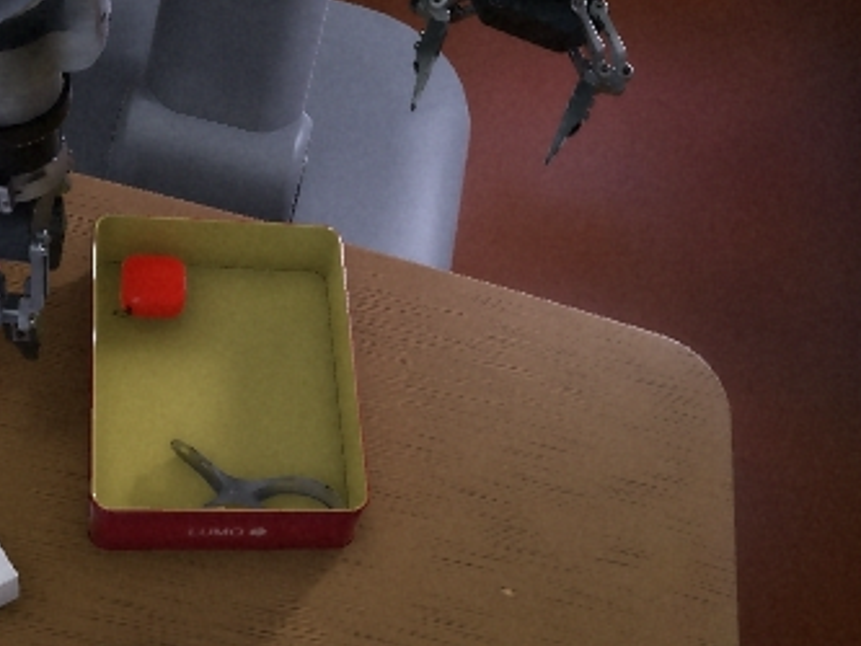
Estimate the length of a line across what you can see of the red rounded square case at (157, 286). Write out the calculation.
Physical size ≈ 4.6 cm
Endpoints: (121, 286), (186, 286)
Size in the image = 186 − 121 = 65 px
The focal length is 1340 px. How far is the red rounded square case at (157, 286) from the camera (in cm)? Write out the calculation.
Depth = focal length × physical size ÷ size in the image = 1340 × 4.6 ÷ 65 = 94.8 cm
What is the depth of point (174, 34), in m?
1.36
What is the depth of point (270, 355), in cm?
97.6
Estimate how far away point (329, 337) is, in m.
1.00
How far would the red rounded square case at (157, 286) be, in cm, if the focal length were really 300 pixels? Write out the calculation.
Depth = focal length × physical size ÷ size in the image = 300 × 4.6 ÷ 65 = 21.2 cm
